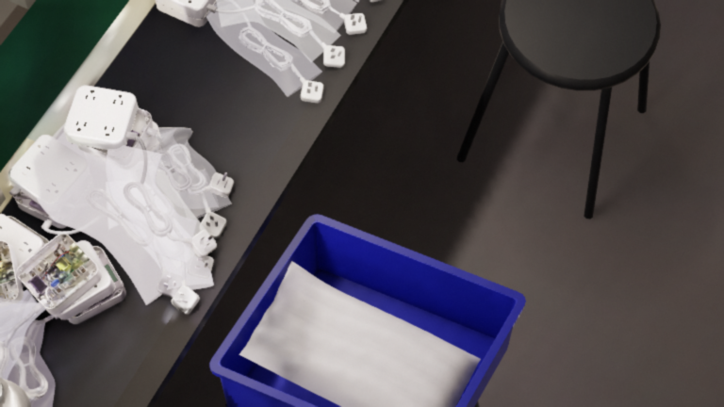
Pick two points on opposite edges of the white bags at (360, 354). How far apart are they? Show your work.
True span: about 17.1 cm
Endpoints: (335, 403), (383, 311)
Span in the image = sqrt((383 - 335)^2 + (403 - 311)^2) = 104 px
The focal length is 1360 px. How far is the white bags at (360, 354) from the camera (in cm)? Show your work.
Depth = focal length * true span / span in the image = 1360 * 17.1 / 104 = 223.6 cm
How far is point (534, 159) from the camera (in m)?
3.14
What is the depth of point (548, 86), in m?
3.24
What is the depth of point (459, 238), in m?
3.04
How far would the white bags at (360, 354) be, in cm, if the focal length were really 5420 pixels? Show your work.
Depth = focal length * true span / span in the image = 5420 * 17.1 / 104 = 891.2 cm
